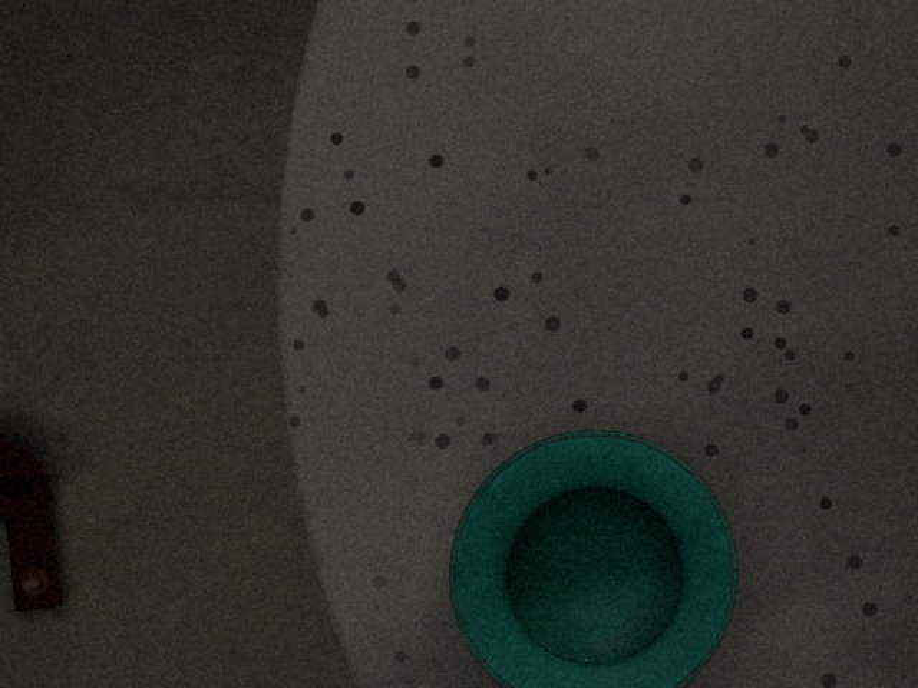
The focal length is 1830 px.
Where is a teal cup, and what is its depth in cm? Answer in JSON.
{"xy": [617, 599], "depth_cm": 36.8}
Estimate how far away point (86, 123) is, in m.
0.99
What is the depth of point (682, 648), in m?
0.33
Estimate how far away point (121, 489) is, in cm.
95.8
